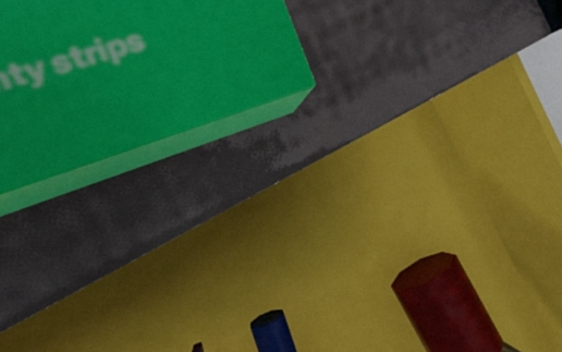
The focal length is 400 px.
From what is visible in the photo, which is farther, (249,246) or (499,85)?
(249,246)

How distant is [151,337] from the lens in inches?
5.23

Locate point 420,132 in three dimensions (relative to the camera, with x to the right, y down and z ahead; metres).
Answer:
(0.053, -0.017, 0.142)

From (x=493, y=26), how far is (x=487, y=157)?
56 millimetres

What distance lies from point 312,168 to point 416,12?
0.07 meters

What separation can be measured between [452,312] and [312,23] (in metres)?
0.09

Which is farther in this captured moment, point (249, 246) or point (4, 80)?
point (249, 246)

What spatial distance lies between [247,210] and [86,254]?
0.07 meters

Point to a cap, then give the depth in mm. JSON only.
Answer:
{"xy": [465, 317], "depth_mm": 115}

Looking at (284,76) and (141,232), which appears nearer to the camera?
(284,76)

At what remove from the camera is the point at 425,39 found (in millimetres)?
82

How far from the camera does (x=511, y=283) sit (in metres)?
0.15

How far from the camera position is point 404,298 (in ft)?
0.40

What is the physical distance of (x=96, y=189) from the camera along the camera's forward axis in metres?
0.08

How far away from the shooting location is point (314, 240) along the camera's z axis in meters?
0.14

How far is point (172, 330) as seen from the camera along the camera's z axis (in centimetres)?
13.4

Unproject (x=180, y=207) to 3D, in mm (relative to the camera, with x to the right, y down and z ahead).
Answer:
(-18, 6, 77)

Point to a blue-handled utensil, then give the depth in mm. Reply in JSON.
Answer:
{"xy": [269, 343], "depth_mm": 124}

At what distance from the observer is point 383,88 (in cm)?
8.1
